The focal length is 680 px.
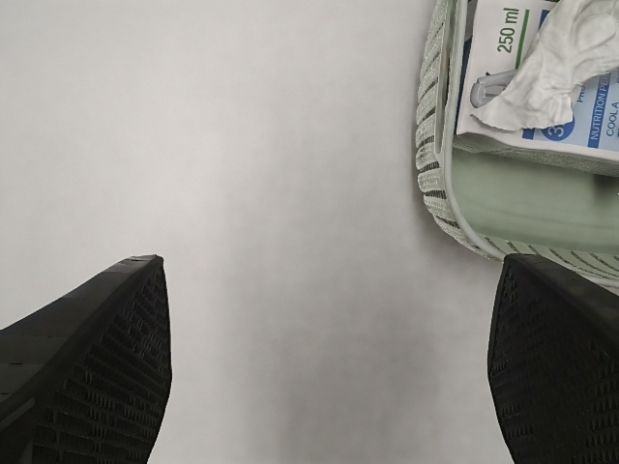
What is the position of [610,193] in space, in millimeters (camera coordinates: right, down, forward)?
(148, -19, 332)

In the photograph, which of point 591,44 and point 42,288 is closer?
point 591,44

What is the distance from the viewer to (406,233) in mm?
329

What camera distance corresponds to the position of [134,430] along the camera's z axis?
0.09 metres

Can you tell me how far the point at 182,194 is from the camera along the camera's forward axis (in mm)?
320

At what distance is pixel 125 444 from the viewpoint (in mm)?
88

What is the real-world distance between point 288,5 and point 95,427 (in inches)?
10.92

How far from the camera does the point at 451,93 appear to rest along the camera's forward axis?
22.3 centimetres

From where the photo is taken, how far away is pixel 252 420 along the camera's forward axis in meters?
0.33

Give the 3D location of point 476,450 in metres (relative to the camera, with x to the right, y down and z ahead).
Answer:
(0.083, 0.109, 0.336)

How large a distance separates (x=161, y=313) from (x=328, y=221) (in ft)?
0.74

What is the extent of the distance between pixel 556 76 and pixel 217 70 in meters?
0.15

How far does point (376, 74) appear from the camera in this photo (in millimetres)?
325

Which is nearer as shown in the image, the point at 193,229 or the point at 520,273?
the point at 520,273

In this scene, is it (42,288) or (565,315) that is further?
(42,288)

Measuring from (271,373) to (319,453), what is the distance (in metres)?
0.05

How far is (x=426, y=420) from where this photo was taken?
1.093 ft
